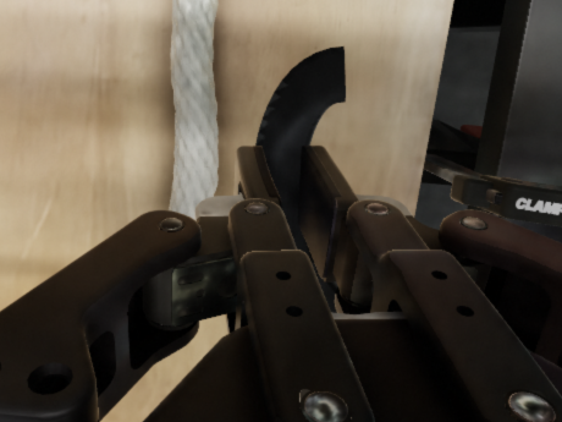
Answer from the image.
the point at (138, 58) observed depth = 23.5 cm.
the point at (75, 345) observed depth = 8.2 cm.
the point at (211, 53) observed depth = 22.8 cm.
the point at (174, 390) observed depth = 8.3 cm.
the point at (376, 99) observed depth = 26.1 cm.
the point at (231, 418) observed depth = 7.7 cm.
